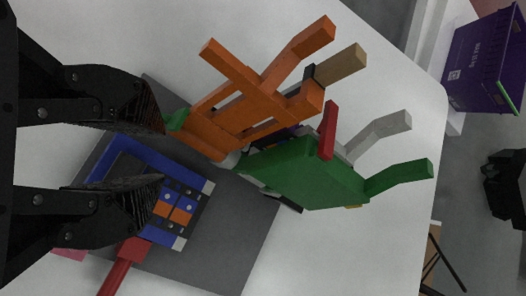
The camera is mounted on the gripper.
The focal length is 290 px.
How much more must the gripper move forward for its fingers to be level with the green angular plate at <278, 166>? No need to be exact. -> 7 centimeters
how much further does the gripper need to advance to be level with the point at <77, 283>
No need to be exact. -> 7 centimeters
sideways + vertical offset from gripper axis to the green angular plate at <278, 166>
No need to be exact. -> right: 8 centimeters / down: 1 centimeter
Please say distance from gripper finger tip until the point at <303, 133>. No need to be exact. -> 12 centimeters
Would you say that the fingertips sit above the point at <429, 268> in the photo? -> yes
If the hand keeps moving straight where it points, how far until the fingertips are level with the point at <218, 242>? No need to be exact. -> 14 centimeters
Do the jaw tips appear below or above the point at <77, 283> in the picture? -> above
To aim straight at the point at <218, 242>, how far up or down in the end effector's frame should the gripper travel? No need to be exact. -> down: 10 centimeters
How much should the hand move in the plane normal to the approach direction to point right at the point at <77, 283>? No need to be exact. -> left: 11 centimeters / down: 12 centimeters
